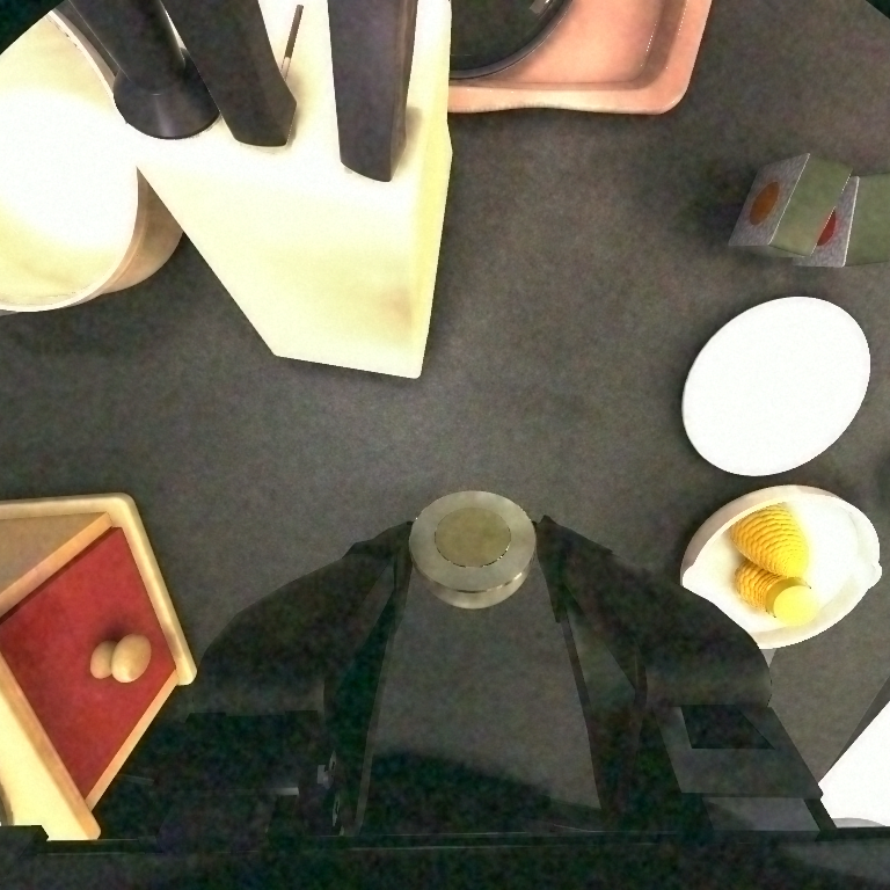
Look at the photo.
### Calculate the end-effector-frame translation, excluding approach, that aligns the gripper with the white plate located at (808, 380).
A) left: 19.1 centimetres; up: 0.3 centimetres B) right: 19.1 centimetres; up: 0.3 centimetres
B

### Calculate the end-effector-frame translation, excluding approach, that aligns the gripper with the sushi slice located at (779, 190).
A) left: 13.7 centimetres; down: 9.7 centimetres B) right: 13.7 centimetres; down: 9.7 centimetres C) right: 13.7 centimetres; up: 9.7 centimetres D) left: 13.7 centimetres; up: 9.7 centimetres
C

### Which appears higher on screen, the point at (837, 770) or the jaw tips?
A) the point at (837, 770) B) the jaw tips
B

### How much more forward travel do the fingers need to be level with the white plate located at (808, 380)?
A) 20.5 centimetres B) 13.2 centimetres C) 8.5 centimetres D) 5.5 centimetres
B

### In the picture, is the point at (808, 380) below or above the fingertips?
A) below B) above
B

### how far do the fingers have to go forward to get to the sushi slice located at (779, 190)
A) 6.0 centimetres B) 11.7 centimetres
B

